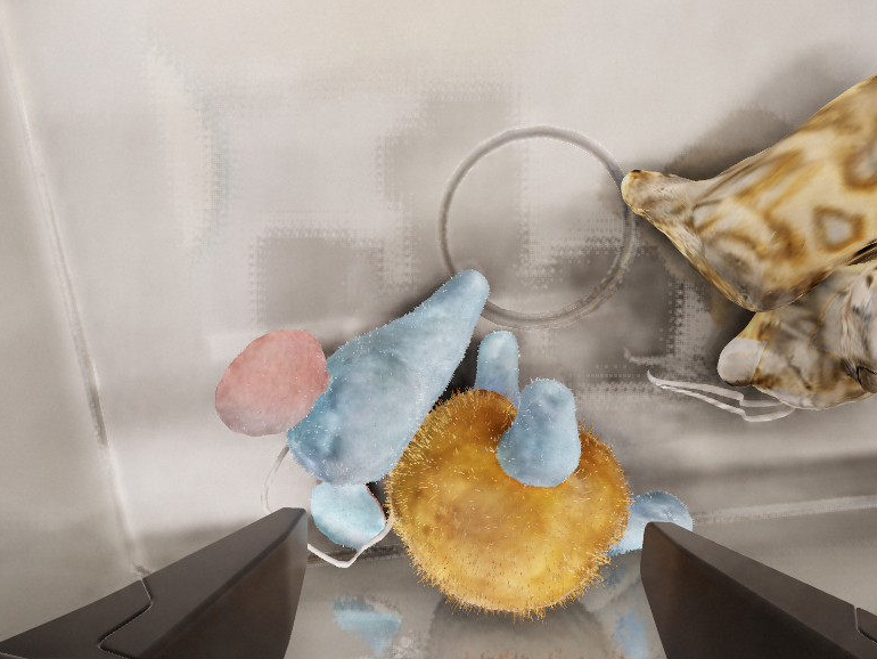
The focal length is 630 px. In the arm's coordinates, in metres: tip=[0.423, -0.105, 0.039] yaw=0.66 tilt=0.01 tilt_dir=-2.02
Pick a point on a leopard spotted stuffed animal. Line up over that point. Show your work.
Leopard spotted stuffed animal: pixel (854, 193)
Spot straight below the gripper: (465, 467)
Gap right in the picture ≈ 0.061 m
Gap up in the picture ≈ 0.060 m
Picture right, in the arm's axes = (cos(yaw), sin(yaw)) = (cos(0.66), sin(0.66)) = (0.790, 0.613)
Picture up, in the arm's axes = (-sin(yaw), cos(yaw)) = (-0.613, 0.790)
Move = gap right × picture right + gap up × picture up = 0.061 × (0.790, 0.613) + 0.060 × (-0.613, 0.790) = (0.011, 0.085) m
New position = tip + move = (0.423, -0.105) + (0.011, 0.085) = (0.434, -0.020) m
Length of the move = √(0.011² + 0.085²) = 0.086 m
Lined up to begin with (within 0.02 m)? 0.086 ≥ 0.02, so no
